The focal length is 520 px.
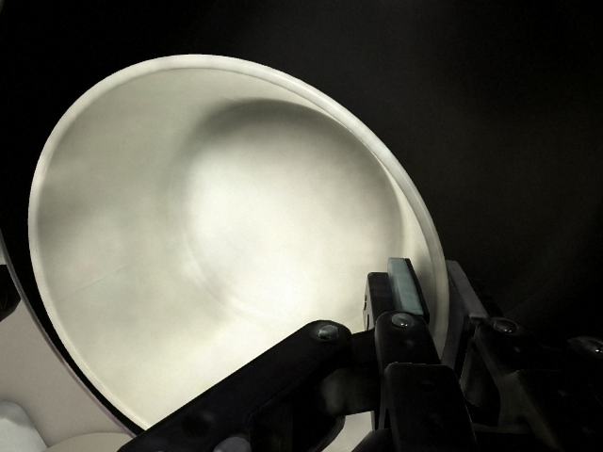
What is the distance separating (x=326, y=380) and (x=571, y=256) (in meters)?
0.173

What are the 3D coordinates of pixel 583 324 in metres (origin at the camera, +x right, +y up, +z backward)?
(0.121, -0.042, -0.223)

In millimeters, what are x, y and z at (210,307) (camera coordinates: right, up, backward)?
(-39, -35, -221)

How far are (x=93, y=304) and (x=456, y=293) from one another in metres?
0.125

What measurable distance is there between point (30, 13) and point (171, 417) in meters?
0.148

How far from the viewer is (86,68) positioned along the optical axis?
0.217 m

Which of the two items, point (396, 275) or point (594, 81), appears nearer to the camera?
point (396, 275)

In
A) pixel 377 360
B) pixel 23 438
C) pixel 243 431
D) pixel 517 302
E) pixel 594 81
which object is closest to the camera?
pixel 243 431

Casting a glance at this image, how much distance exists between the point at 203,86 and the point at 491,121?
136 mm

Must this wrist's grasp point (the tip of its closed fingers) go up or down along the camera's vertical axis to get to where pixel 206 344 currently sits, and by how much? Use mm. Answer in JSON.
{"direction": "down", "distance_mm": 28}

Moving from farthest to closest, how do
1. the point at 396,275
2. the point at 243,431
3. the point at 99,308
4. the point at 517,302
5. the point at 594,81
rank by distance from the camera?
the point at 517,302
the point at 594,81
the point at 99,308
the point at 396,275
the point at 243,431

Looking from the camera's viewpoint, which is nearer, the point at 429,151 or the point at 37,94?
the point at 37,94

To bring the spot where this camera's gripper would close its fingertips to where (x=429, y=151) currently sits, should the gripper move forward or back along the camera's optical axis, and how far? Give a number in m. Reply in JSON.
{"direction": "forward", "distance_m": 0.077}

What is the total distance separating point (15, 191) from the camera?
196 mm

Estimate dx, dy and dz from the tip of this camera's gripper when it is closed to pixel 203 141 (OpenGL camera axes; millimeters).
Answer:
(-75, 52, -39)

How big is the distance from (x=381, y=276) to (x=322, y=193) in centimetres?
5.3

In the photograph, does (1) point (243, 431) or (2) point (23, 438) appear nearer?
(1) point (243, 431)

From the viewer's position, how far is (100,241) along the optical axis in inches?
7.42

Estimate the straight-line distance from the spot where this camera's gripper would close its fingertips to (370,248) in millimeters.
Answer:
37

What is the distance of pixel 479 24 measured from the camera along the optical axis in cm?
22.0

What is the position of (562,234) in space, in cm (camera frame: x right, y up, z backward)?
(12.0, -0.4, -23.9)

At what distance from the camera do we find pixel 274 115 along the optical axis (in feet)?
0.636

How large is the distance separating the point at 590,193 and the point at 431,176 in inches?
2.71

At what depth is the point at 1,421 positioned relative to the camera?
0.367 metres

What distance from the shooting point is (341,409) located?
11.6 cm

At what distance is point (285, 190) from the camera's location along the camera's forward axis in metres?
0.203

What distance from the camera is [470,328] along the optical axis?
127mm
